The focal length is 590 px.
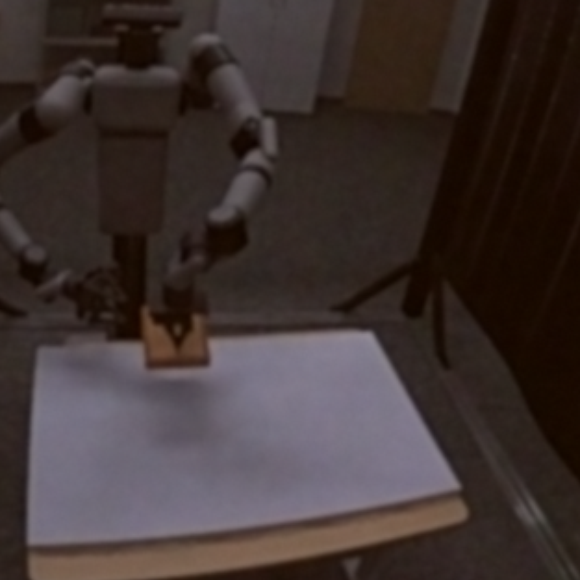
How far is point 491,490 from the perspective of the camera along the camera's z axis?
1823 mm

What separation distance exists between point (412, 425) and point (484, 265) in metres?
1.550

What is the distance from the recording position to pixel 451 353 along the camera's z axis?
242.7 cm

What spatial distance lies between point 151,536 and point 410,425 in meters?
0.582

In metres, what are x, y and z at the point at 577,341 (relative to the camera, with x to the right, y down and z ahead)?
(1.013, 0.194, 1.899)

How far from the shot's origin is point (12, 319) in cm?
214.2

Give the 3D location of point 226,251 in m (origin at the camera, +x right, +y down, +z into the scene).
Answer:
(-0.098, -0.060, 0.910)

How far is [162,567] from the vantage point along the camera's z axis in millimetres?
876

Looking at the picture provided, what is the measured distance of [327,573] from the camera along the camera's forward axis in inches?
59.55

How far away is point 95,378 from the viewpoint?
118.1cm

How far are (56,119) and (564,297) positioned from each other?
5.813 feet

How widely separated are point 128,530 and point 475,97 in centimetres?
180.6

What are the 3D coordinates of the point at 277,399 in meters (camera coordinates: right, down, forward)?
(-0.029, 0.229, 1.215)

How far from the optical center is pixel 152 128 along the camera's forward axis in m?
1.251

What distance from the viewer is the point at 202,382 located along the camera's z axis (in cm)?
122.4

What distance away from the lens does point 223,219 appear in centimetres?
88.9

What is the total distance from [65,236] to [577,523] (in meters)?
2.524

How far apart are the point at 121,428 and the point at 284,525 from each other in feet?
1.185
